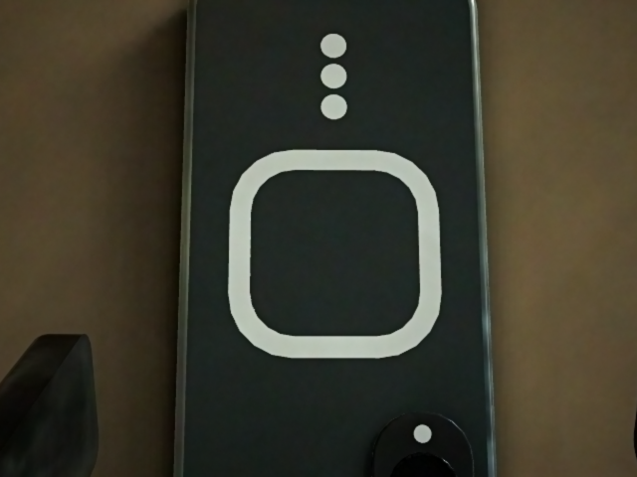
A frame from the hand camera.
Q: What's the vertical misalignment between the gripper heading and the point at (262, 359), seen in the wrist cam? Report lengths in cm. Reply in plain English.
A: Moving 2.2 centimetres down aligns it.
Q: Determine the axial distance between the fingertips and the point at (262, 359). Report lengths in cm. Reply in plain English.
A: The point at (262, 359): 4.7 centimetres.
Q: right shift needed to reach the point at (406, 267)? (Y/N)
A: Y
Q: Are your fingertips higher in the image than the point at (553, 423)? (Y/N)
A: Y.
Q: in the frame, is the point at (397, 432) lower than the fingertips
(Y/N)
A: Y.
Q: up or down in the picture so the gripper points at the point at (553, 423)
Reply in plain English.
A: Down, as the camera sees it.
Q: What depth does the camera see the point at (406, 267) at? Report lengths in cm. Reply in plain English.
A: Depth: 18.9 centimetres.
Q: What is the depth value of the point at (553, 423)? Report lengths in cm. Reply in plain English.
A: Roughly 19.3 centimetres.
